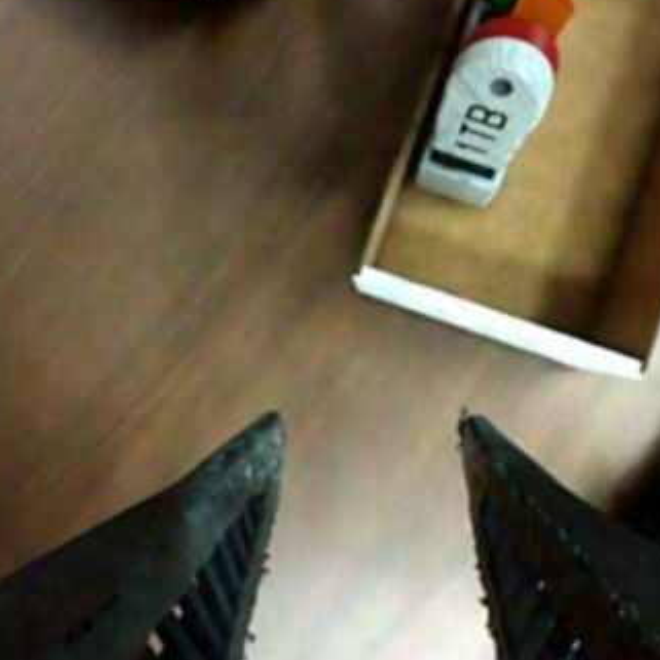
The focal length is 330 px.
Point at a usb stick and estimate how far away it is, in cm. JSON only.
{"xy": [506, 58], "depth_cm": 13.0}
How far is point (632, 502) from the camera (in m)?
0.24
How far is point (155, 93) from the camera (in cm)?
24.7
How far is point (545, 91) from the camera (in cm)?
13.9
